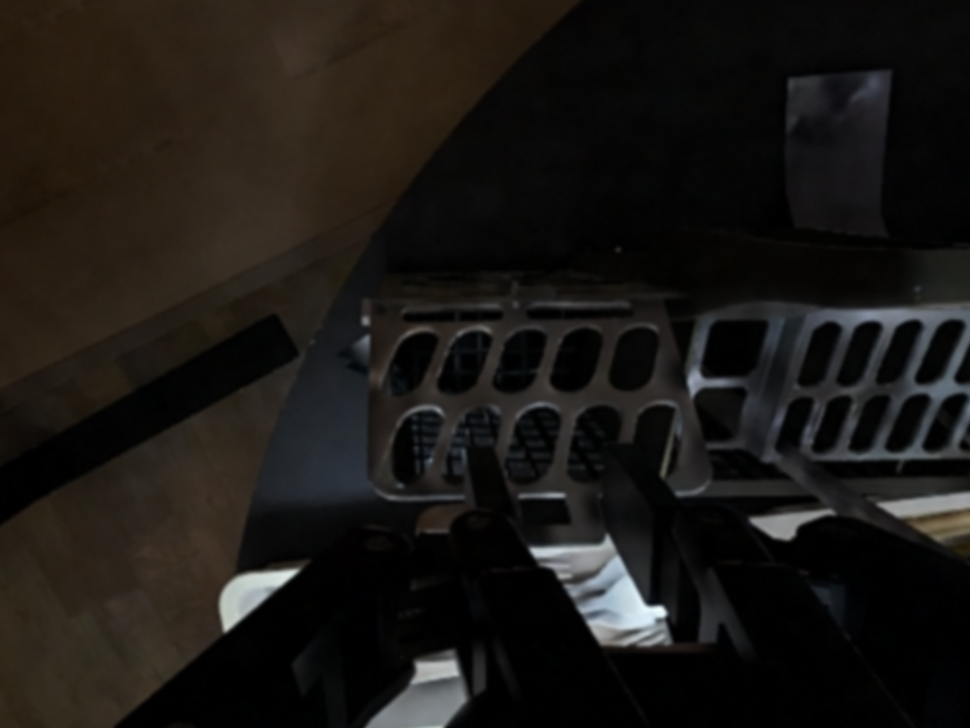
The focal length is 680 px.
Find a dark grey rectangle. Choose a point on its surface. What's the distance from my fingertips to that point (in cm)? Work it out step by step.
Where the fingertips would meet: pixel (547, 481), depth: about 16.8 cm
Dark grey rectangle: pixel (821, 151), depth: about 33.8 cm
Forward = object depth - fingertip depth = 33.8 - 16.8 = 17.0 cm
Right of the fingertips: about 17.4 cm
Down from the fingertips: about -13.8 cm
Total distance = sqrt(forward^2 + right^2 + down^2) = sqrt(17.0^2 + 17.4^2 + (-13.8)^2) = 28.0 cm
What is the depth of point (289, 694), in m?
0.083
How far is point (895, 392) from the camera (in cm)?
22.0
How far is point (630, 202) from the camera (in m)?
0.345
